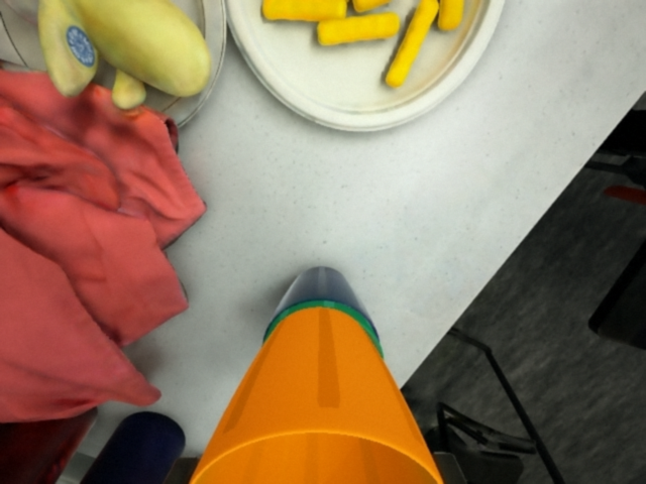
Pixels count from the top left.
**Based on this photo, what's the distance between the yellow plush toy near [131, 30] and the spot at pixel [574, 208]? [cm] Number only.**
141.4

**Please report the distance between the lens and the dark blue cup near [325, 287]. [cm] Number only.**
22.2

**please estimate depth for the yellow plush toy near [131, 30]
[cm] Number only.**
16.7

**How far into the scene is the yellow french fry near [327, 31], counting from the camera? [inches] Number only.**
8.2

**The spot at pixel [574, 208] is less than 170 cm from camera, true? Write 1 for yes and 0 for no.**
1

